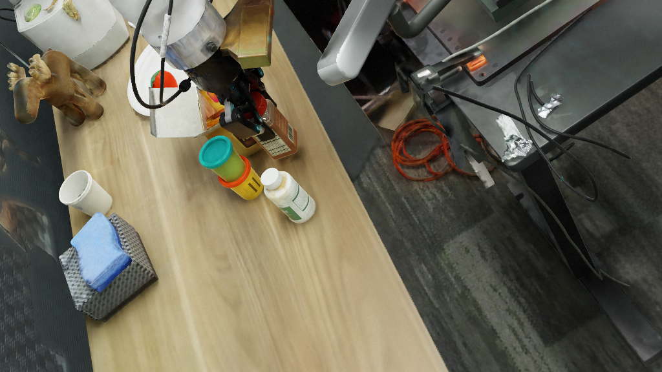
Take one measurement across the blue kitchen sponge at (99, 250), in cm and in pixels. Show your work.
Real size ≈ 7.4 cm
Endpoints: (80, 269), (118, 233)
Size in pixels = √((118 - 80)² + (269 - 233)²) = 52 px
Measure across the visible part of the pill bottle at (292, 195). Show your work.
Real size ≈ 4.2 cm
Endpoints: (280, 209), (301, 187)
Size in pixels = √((301 - 280)² + (209 - 187)²) = 30 px
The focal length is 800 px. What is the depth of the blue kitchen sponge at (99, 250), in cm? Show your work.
Depth = focal length × real size / size in pixels = 800 × 7.4 / 52 = 113.8 cm
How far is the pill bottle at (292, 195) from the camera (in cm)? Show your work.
Depth = focal length × real size / size in pixels = 800 × 4.2 / 30 = 112.0 cm
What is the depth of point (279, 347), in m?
1.017
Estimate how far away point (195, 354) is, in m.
1.073
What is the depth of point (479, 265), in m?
2.156
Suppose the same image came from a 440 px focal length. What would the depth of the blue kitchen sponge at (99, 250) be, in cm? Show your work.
Depth = focal length × real size / size in pixels = 440 × 7.4 / 52 = 62.6 cm
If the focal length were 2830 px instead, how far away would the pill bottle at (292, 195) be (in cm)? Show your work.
Depth = focal length × real size / size in pixels = 2830 × 4.2 / 30 = 396.2 cm
